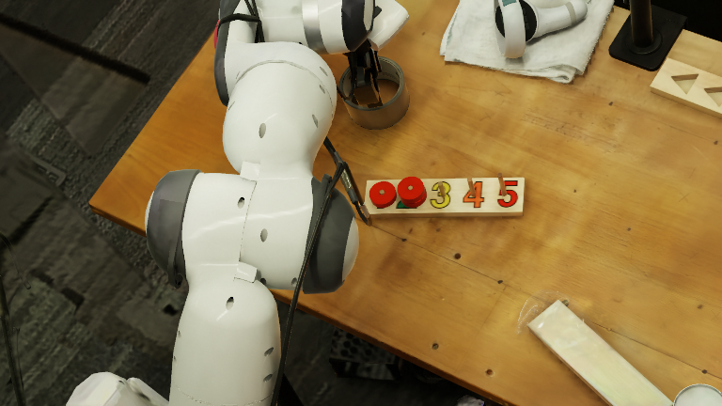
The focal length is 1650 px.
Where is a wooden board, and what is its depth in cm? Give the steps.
Pixel: (690, 85)
Opposite edges: (684, 106), (698, 68)
Size in the image = √((698 − 684)² + (106 − 68)²) = 40 px
Actual size ≈ 5.6 cm
Distance = focal length × actual size / size in the image = 1650 × 5.6 / 40 = 231.0 cm
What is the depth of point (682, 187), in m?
2.145
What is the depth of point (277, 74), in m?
1.703
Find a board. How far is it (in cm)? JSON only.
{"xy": [572, 324], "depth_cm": 204.8}
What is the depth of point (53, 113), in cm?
351.5
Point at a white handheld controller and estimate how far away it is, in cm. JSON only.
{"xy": [512, 14], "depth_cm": 222.4}
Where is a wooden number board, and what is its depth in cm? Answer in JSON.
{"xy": [501, 197], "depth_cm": 217.6}
